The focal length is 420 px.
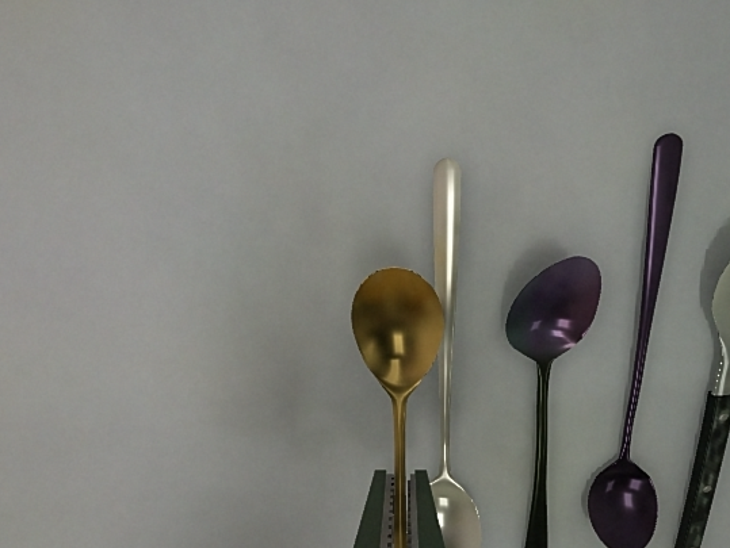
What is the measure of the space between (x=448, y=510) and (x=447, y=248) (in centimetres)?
14.1

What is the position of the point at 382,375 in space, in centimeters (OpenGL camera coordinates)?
(0.6, -3.4, -13.8)

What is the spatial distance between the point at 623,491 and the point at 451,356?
0.426 ft

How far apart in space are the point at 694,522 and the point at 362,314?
232 mm

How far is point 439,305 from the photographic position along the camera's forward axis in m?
0.120

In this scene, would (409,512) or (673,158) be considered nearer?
(409,512)

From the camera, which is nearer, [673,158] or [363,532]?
[363,532]

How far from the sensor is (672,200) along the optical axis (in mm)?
166

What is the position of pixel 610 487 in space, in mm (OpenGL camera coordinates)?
(131, -115, -208)

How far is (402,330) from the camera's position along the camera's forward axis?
13.4 cm

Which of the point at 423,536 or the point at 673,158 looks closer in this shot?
the point at 423,536

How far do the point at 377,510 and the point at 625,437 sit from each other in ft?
0.463

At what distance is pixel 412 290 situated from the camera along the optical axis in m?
0.120

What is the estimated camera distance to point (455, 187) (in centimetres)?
16.8

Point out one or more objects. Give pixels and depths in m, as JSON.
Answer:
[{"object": "dark purple spoon", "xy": [612, 494], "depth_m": 0.208}]

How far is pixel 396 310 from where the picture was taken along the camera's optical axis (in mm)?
129

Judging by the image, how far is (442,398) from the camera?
0.190 metres

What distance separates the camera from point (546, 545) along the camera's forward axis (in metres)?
0.214
